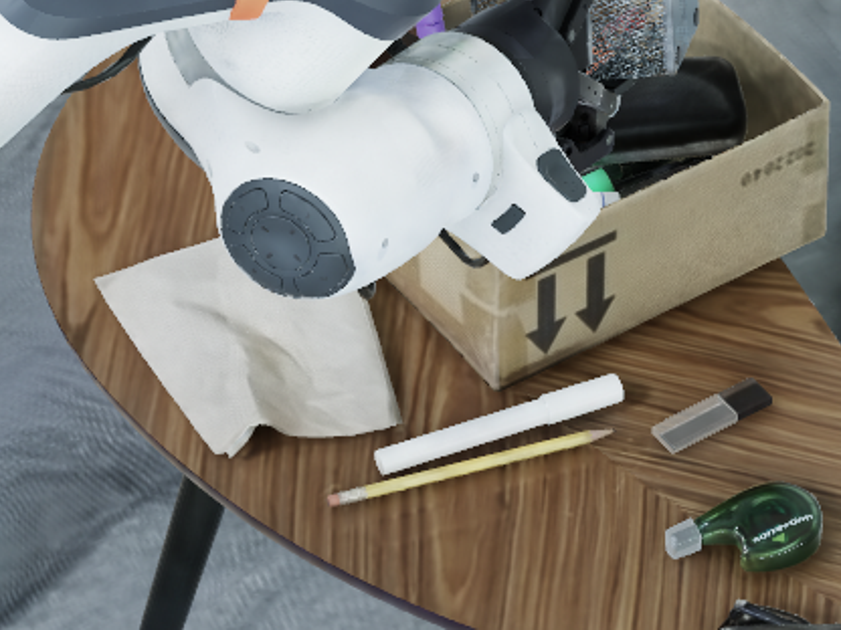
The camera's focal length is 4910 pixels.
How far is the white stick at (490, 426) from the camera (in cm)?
280.8
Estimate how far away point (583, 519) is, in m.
2.702
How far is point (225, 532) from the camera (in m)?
3.328
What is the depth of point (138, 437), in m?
3.361
